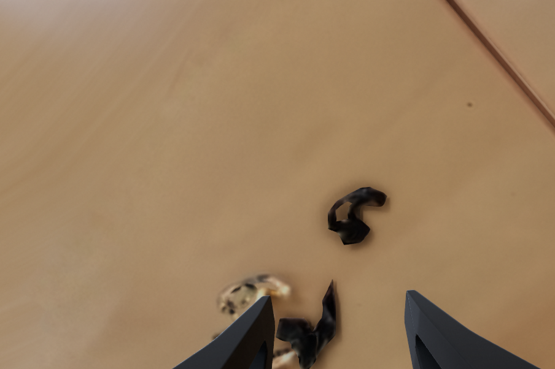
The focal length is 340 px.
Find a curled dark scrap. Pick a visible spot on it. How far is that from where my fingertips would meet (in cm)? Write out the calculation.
Where the fingertips would meet: at (338, 307), depth ~ 11.6 cm
Curled dark scrap: at (348, 234), depth ~ 19.6 cm
Ahead = object depth - fingertip depth = 19.6 - 11.6 = 8.0 cm
Right of the fingertips ~ 0.8 cm
Down from the fingertips ~ -2.2 cm
Straight-line distance = sqrt(ahead**2 + right**2 + down**2) = sqrt(8.0**2 + 0.8**2 + (-2.2)**2) = 8.3 cm
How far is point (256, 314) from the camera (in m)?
0.095
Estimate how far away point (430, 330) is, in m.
0.087
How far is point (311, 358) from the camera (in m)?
0.206
